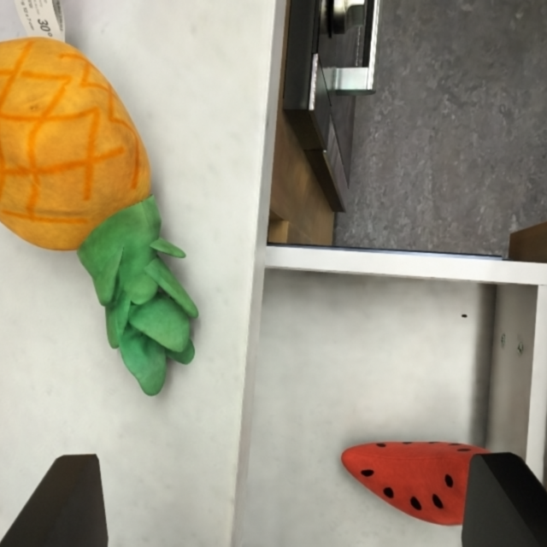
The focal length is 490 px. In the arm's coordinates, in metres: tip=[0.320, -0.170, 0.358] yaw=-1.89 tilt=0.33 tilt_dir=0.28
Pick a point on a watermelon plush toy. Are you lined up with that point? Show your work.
Watermelon plush toy: at (421, 492)
Going straight down, the gripper lands at: (349, 327)
Offset right in the image ≈ 0.049 m
Offset up in the image ≈ -0.102 m
Image right, in the arm's axes = (cos(yaw), sin(yaw)) = (cos(-1.89), sin(-1.89)) = (-0.314, -0.949)
Image up, in the arm's axes = (-sin(yaw), cos(yaw)) = (0.949, -0.314)
Move = offset right * image right + offset up * image up = 0.049 * (-0.314, -0.949) + (-0.102) * (0.949, -0.314) = (-0.112, -0.014) m
New position = tip + move = (0.320, -0.170) + (-0.112, -0.014) = (0.208, -0.184) m
Distance to move = sqrt((-0.112)^2 + (-0.014)^2) = 0.113 m
Lined up (within 0.02 m)? 0.113 >= 0.02, so no
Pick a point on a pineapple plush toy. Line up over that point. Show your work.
Pineapple plush toy: at (47, 111)
Going straight down, the gripper lands at: (349, 327)
Offset right in the image ≈ -0.103 m
Offset up in the image ≈ 0.100 m
Image right, in the arm's axes = (cos(yaw), sin(yaw)) = (cos(-1.89), sin(-1.89)) = (-0.314, -0.949)
Image up, in the arm's axes = (-sin(yaw), cos(yaw)) = (0.949, -0.314)
Move = offset right * image right + offset up * image up = -0.103 * (-0.314, -0.949) + 0.100 * (0.949, -0.314) = (0.127, 0.066) m
New position = tip + move = (0.320, -0.170) + (0.127, 0.066) = (0.447, -0.104) m
Distance to move = sqrt(0.127^2 + 0.066^2) = 0.143 m
Lined up before the move (within 0.02 m)? 0.143 >= 0.02, so no
